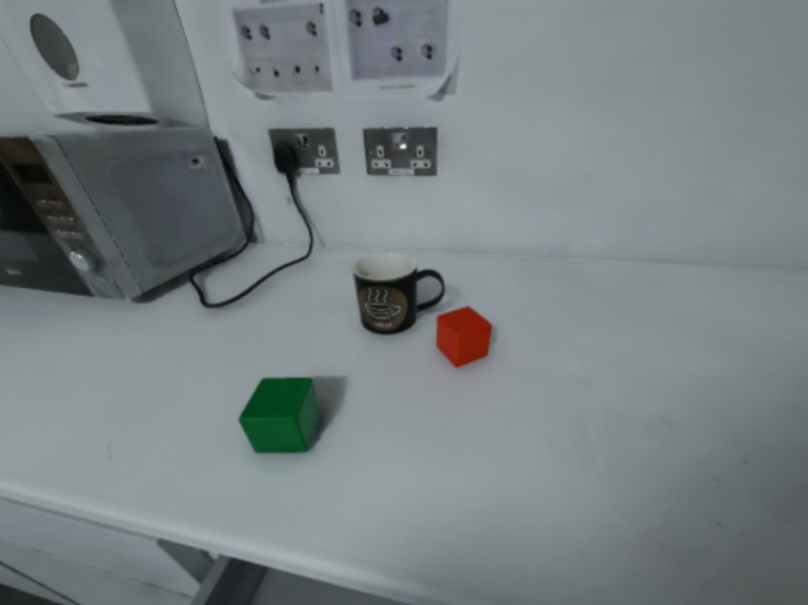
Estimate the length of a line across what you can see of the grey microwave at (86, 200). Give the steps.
Actual size ≈ 26.2 cm
Opposite edges: (85, 130), (89, 296)
Apparent size = √((89 - 85)² + (296 - 130)²) = 166 px
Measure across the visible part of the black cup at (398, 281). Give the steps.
Actual size ≈ 11.9 cm
Opposite edges: (394, 253), (407, 330)
Apparent size = √((407 - 394)² + (330 - 253)²) = 78 px
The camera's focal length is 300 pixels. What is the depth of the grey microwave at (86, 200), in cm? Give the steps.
Distance from the camera = focal length × actual size / apparent size = 300 × 26.2 / 166 = 47.3 cm
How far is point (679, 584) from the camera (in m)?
0.20
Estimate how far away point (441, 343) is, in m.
0.39
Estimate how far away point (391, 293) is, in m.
0.40
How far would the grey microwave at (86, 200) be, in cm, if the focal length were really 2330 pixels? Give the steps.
Distance from the camera = focal length × actual size / apparent size = 2330 × 26.2 / 166 = 367.7 cm
